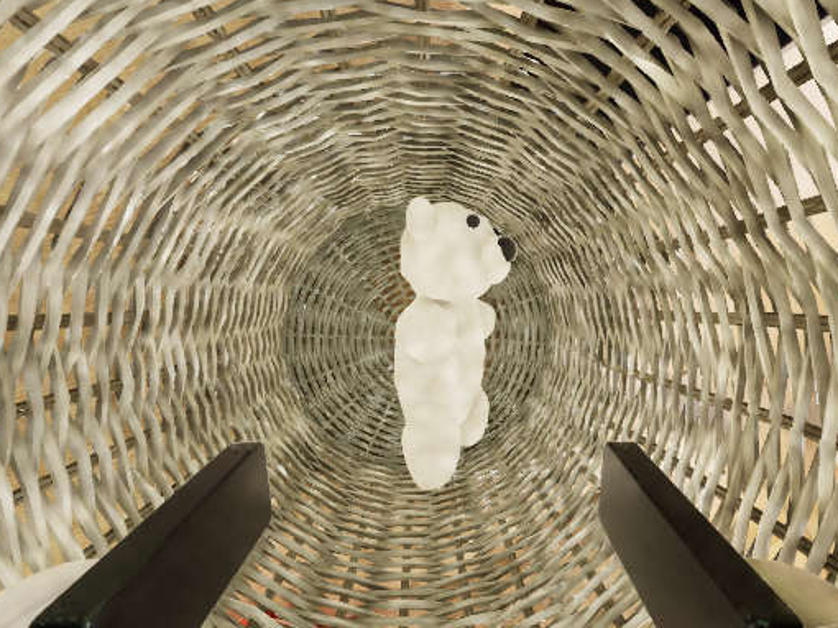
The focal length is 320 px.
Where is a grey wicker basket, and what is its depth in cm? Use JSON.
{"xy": [587, 288], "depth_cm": 17.0}
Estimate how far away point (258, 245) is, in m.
0.158
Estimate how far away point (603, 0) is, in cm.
7.6
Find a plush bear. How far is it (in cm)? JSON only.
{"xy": [451, 401], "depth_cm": 14.9}
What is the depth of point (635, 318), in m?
0.142
